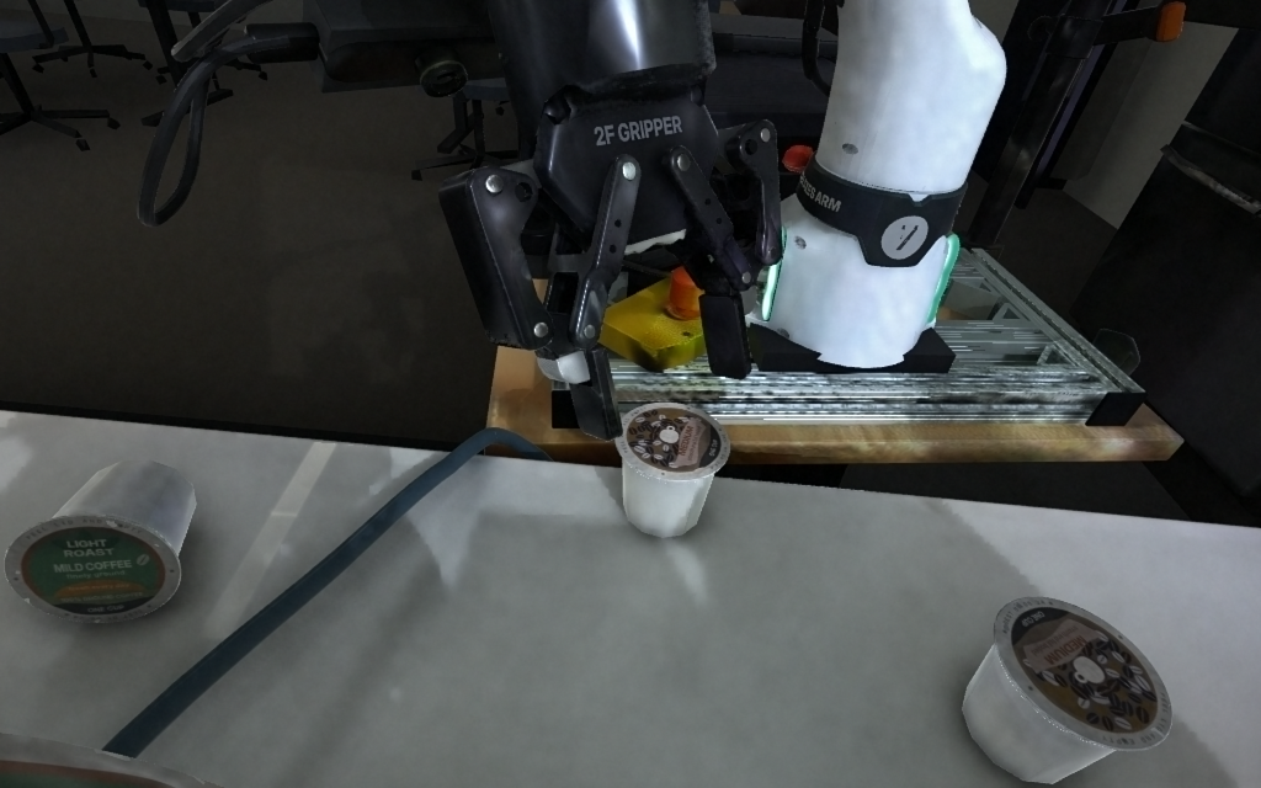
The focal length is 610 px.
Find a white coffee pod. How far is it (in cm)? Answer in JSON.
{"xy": [661, 474], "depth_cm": 24.9}
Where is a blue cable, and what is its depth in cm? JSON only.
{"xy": [126, 740], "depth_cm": 16.7}
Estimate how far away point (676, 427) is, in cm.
27.1
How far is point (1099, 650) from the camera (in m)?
0.200
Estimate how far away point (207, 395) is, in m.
1.636
